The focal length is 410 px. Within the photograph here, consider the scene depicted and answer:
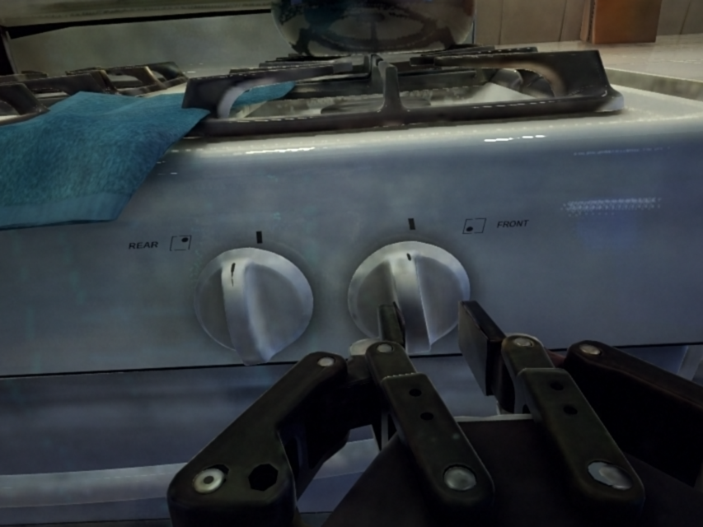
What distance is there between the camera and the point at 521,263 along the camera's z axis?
0.656ft

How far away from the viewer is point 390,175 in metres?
0.19

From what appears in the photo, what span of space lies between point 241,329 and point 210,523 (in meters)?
0.11

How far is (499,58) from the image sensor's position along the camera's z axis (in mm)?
256

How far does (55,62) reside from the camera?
68.2 cm

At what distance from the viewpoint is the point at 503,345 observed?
124 millimetres

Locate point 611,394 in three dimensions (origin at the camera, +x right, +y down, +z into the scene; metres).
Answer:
(0.079, 0.040, 0.122)

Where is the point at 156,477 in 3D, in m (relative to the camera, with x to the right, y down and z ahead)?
(-0.098, 0.107, 0.208)

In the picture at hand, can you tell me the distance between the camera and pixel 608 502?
6.6 cm

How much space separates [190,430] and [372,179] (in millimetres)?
194

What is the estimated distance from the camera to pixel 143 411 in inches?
9.92

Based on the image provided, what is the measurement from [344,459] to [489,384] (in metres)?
0.11

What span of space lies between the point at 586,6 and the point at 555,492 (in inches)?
31.48

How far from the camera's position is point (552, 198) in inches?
7.55

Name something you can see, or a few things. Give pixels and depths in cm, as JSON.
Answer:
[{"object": "blue towel", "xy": [84, 160], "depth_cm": 16.7}, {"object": "burner grate", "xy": [544, 81], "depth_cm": 29.8}, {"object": "stove knob", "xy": [260, 294], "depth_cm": 19.0}]

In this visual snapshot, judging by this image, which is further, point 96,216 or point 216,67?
point 216,67

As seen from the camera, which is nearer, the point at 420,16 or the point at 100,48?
the point at 420,16

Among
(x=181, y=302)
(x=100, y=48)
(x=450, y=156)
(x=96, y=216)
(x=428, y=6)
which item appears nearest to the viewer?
(x=96, y=216)
